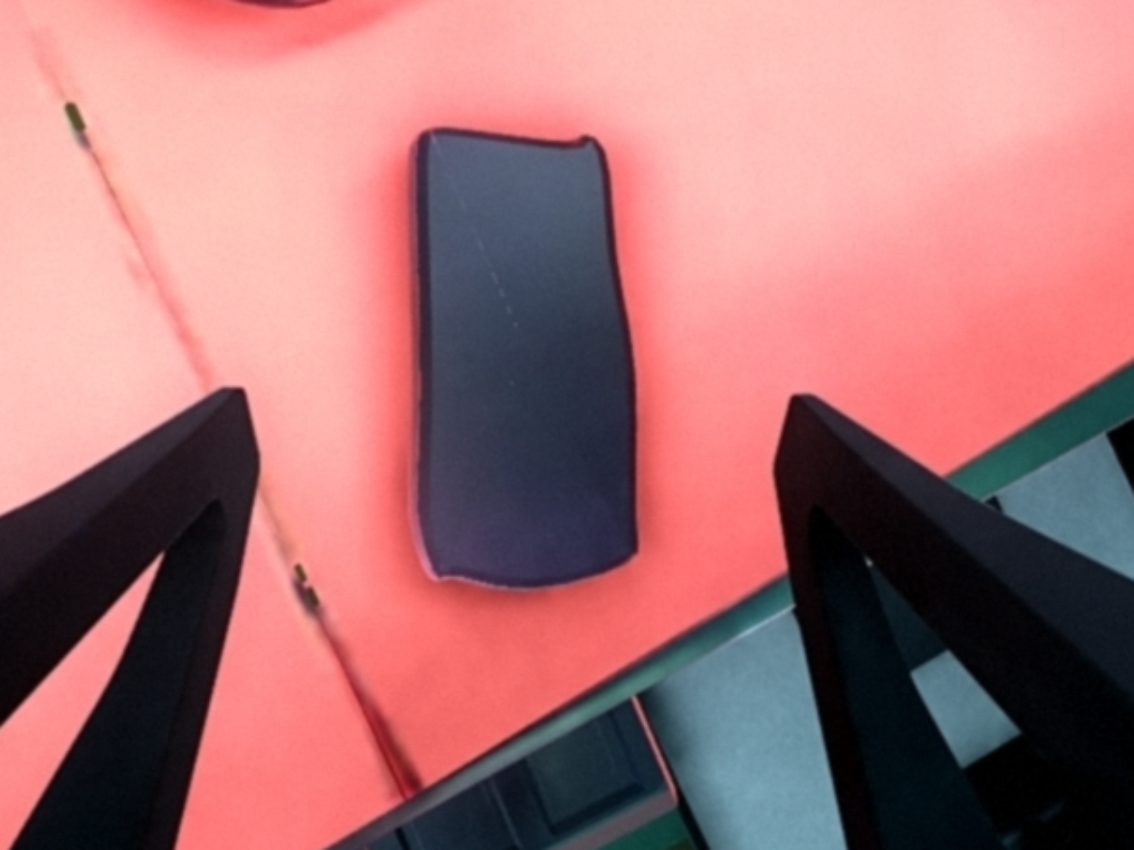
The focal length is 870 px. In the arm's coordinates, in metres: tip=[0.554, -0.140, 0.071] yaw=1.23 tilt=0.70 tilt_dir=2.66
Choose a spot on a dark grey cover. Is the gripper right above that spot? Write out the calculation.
Dark grey cover: pixel (508, 309)
Where the gripper would land: (490, 417)
Offset right in the picture ≈ 0.002 m
Offset up in the picture ≈ 0.020 m
Picture right, in the arm's axes = (cos(yaw), sin(yaw)) = (cos(1.23), sin(1.23)) = (0.334, 0.942)
Picture up, in the arm's axes = (-sin(yaw), cos(yaw)) = (-0.942, 0.334)
Move = offset right × picture right + offset up × picture up = 0.002 × (0.334, 0.942) + 0.020 × (-0.942, 0.334) = (-0.018, 0.009) m
Target = tip + move = (0.554, -0.140) + (-0.018, 0.009) = (0.536, -0.131) m
Distance to move = √((-0.018)² + 0.009²) = 0.02012 m
Lined up (within 0.02 m)? 0.02012 ≥ 0.02, so no
